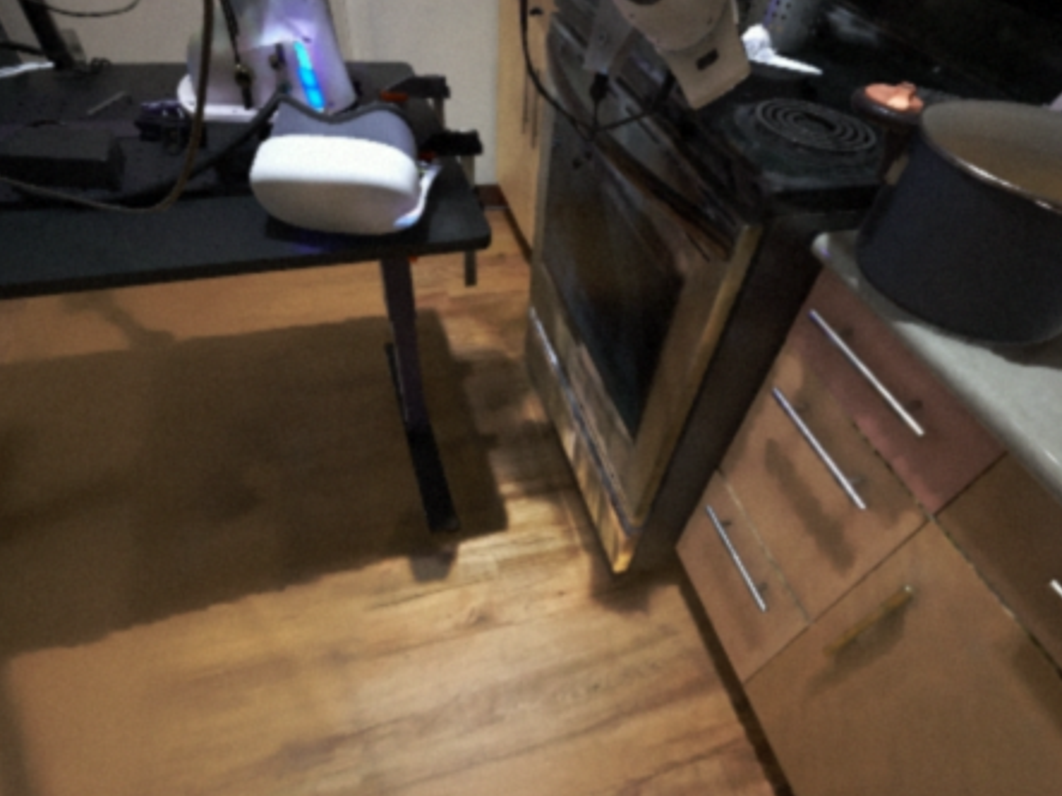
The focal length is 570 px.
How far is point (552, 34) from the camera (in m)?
1.071
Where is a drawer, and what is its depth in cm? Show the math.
Location: (792, 439)
Edge pixels: (745, 416), (874, 569)
Size in pixels = sqrt((874 - 745)^2 + (569 - 416)^2) = 200 px
Real size: about 29.4 cm
Depth = focal length * real size / size in pixels = 570 * 29.4 / 200 = 83.8 cm
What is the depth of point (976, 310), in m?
0.519
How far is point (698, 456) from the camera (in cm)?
98.2
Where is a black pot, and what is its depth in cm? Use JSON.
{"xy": [938, 245], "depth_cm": 50.9}
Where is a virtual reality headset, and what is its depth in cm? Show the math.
Location: (382, 181)
Edge pixels: (254, 158), (438, 174)
Size in pixels = sqrt((438 - 254)^2 + (174 - 158)^2) = 185 px
Real size: about 21.3 cm
Depth = focal length * real size / size in pixels = 570 * 21.3 / 185 = 65.6 cm
